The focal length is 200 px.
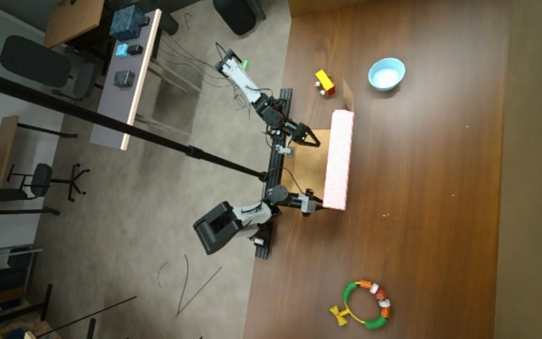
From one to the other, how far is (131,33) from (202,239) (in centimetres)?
201.2

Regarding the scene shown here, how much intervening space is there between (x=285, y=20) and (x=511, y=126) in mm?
2032

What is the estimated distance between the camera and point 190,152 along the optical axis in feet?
1.71

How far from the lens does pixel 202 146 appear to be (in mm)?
2238

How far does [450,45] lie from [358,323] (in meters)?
1.06

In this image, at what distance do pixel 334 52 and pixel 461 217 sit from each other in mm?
803

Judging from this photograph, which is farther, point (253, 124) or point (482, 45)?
point (253, 124)

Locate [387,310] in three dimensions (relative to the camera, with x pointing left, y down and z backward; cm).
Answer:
(-39.4, 47.7, -67.4)

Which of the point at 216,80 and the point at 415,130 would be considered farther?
the point at 216,80

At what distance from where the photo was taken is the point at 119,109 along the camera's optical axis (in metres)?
1.69

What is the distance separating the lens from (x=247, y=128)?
78.95 inches

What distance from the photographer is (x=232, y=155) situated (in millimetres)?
2039

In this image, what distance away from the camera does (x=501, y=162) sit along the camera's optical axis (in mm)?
621

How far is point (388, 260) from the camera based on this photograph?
710mm

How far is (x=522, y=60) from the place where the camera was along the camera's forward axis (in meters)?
0.58

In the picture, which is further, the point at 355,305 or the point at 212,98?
the point at 212,98

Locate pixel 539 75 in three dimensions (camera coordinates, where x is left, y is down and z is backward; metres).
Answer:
(-0.691, -0.241, -0.514)
